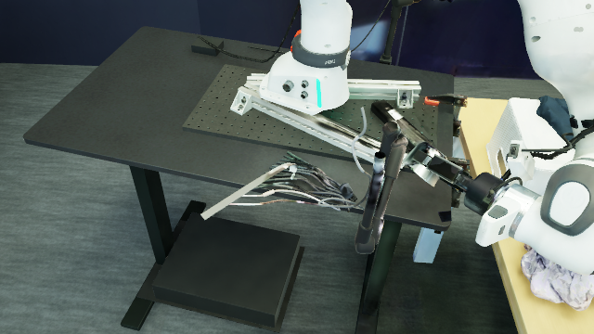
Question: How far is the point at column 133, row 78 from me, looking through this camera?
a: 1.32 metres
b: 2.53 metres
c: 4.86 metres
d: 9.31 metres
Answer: a: 1.32 metres

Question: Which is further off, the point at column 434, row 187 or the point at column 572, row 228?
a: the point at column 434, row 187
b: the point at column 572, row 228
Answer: a: the point at column 434, row 187

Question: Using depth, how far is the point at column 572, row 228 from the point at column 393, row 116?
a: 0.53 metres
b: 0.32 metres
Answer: a: 0.53 metres

